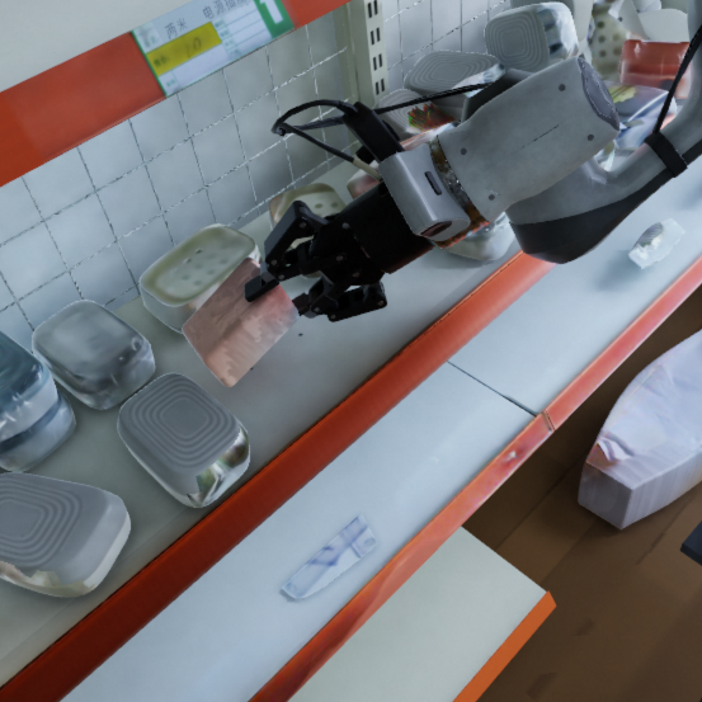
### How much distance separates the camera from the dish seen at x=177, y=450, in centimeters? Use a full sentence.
The estimated depth of the dish seen at x=177, y=450 from the camera is 67.7 cm.

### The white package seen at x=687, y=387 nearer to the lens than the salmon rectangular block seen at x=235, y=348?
no

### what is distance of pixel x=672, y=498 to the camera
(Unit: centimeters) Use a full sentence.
The camera sees pixel x=672, y=498 at a depth of 169.1 cm.

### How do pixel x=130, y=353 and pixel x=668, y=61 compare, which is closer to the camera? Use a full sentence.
Of pixel x=668, y=61 and pixel x=130, y=353, the one nearer the lens is pixel x=130, y=353.

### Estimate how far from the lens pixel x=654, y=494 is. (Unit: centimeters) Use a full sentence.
The camera sees pixel x=654, y=494 at a depth of 162.8 cm.

